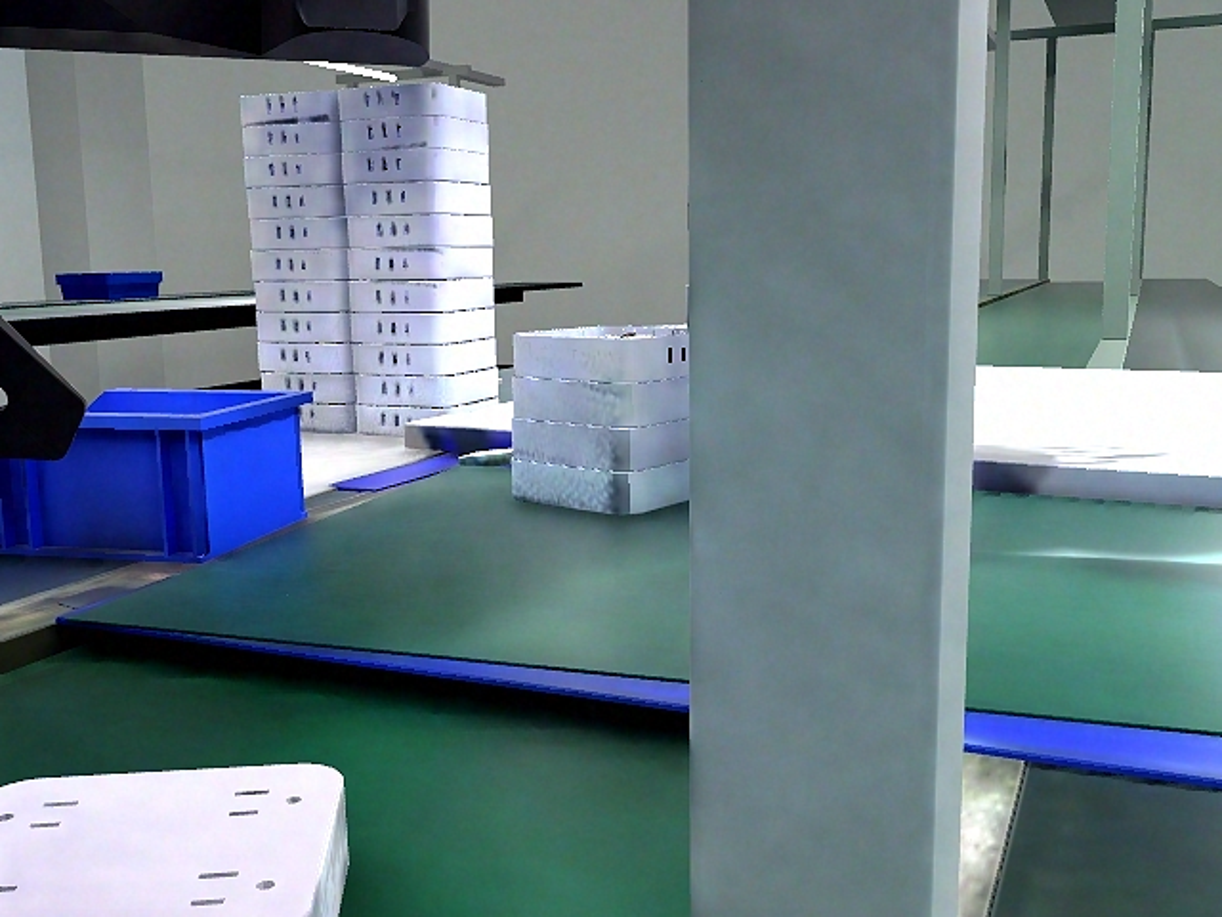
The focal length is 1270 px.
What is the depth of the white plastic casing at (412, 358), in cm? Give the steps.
Physical span ≈ 12.0 cm
Opposite edges: (353, 360), (496, 356)
Span in pixels = √((496 − 353)² + (360 − 356)²) = 143 px
Depth = focal length × physical span ÷ span in pixels = 1270 × 12.0 ÷ 143 = 106.6 cm
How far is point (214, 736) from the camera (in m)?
0.434
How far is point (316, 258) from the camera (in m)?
1.039
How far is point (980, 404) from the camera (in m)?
1.027
